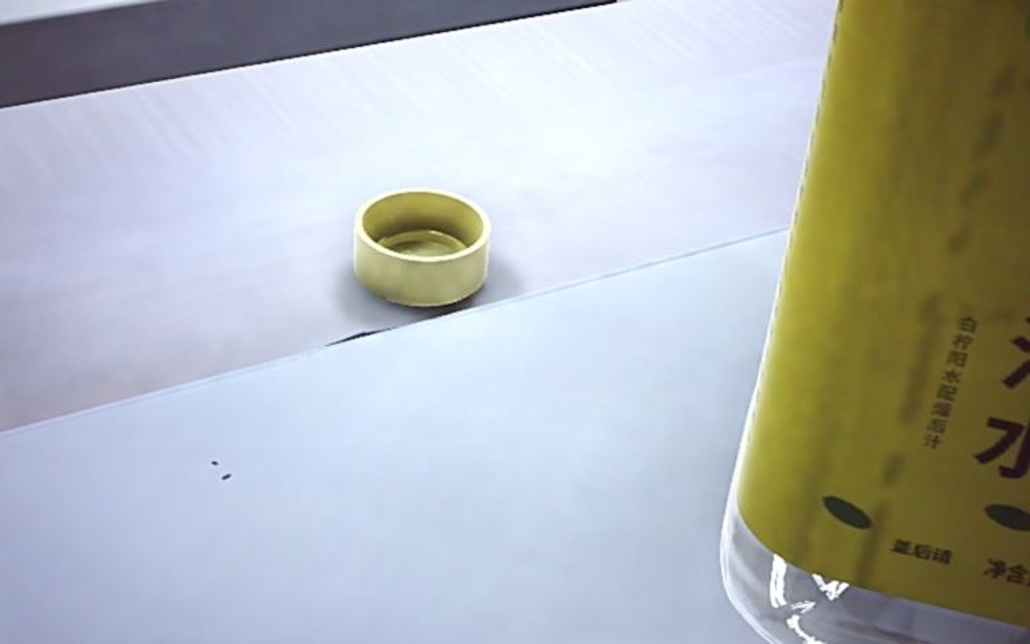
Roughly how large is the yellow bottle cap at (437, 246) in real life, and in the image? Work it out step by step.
Actual span ≈ 3.1 cm
Endpoints: (354, 246), (489, 246)
Span in the image = 489 - 354 = 135 px
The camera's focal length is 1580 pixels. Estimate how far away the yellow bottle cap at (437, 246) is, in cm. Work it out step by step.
Distance from the camera = focal length · actual span / span in the image = 1580 · 3.1 / 135 = 36.3 cm
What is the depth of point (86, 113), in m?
0.416
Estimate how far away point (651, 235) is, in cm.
38.9
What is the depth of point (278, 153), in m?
0.407
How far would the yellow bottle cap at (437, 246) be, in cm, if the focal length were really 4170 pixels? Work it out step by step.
Distance from the camera = focal length · actual span / span in the image = 4170 · 3.1 / 135 = 95.8 cm
